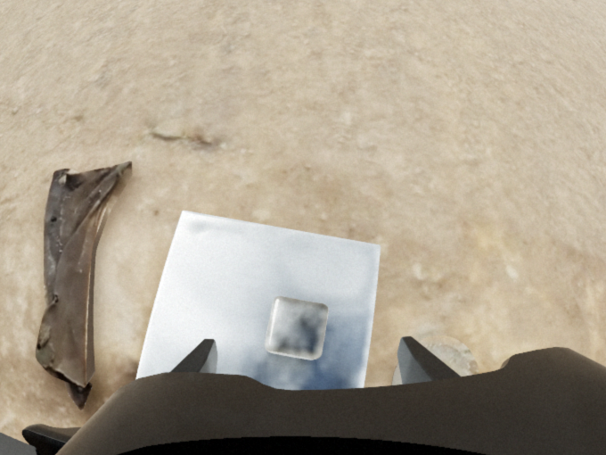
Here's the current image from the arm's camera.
farther target (the spot at (x=362, y=251), the spot at (x=315, y=308)) - the spot at (x=362, y=251)
true distance the dark brown crumpled strip at (x=64, y=328) to the spot at (x=315, y=308) - 20.5 cm
the dark brown crumpled strip at (x=64, y=328) depth value - 21.2 cm
camera-nearest of the spot at (x=214, y=365) and the spot at (x=461, y=348) - the spot at (x=214, y=365)
viewer distance to the spot at (x=249, y=294) - 19.6 cm
3D distance between the spot at (x=421, y=375) and the spot at (x=416, y=348) - 1.3 cm
